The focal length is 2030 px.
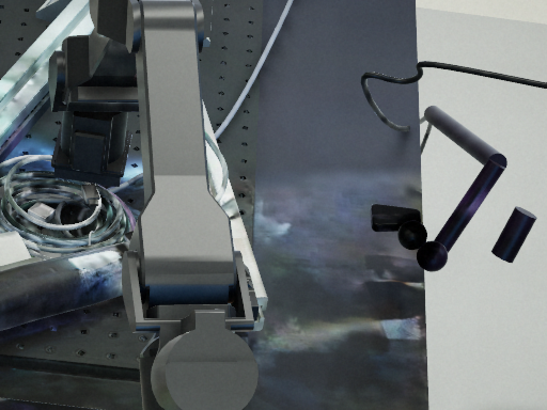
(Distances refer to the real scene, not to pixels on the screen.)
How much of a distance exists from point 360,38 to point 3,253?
53.9cm

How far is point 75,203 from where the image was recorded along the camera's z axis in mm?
1824

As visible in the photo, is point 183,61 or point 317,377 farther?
point 317,377

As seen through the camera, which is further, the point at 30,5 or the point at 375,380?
the point at 30,5

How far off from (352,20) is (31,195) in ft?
1.53

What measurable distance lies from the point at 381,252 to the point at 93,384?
0.32m

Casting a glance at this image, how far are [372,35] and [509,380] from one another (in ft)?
2.80

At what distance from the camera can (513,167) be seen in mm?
3195

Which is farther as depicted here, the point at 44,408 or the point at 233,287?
the point at 44,408

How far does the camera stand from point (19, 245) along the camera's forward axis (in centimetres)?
174.6

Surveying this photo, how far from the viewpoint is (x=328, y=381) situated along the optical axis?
1.72 m

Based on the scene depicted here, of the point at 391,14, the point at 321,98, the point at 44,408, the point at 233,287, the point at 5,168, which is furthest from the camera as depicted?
the point at 391,14

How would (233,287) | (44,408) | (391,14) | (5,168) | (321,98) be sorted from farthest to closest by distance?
(391,14), (321,98), (5,168), (44,408), (233,287)

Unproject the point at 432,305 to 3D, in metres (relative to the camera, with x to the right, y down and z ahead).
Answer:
(0.229, 0.145, 2.921)

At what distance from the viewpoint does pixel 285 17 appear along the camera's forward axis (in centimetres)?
212.3

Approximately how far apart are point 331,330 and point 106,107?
0.906ft

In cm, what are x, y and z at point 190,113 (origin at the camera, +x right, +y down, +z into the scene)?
(-5.5, -6.1, 135.7)

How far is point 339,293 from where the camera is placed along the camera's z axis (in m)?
1.80

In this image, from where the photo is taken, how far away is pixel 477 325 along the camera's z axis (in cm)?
290.3

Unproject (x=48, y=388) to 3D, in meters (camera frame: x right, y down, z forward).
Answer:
(-0.185, 0.151, 1.668)

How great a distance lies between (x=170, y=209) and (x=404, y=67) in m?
0.80

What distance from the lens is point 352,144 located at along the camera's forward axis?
6.468ft

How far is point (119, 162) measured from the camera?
1.80 m
